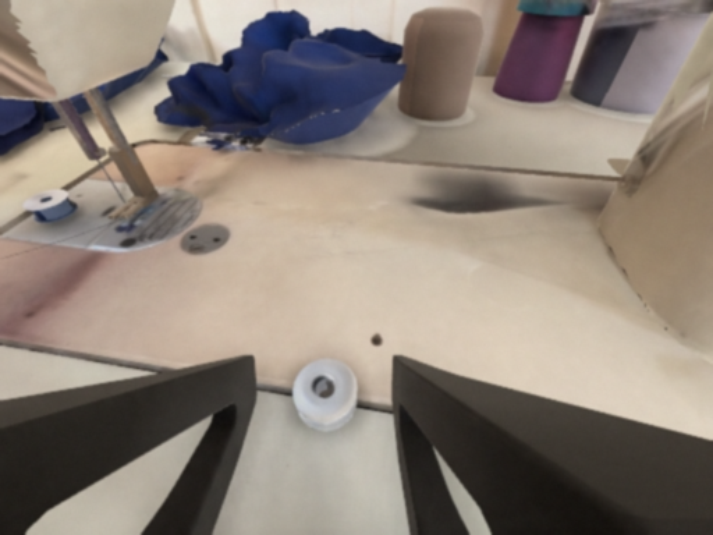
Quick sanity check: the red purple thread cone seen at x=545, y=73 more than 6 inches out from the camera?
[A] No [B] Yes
B
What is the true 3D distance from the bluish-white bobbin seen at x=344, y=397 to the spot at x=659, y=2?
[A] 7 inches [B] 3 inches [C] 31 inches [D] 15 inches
D
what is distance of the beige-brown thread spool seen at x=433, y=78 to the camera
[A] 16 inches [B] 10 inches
B
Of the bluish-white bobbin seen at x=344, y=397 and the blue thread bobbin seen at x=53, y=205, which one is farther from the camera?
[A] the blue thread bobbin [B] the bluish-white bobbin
A
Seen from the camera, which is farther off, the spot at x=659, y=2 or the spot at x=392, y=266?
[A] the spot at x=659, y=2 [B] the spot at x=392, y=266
A
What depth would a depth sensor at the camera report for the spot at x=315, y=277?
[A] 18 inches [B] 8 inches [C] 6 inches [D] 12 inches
C
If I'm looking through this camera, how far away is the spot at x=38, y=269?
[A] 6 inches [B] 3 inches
A
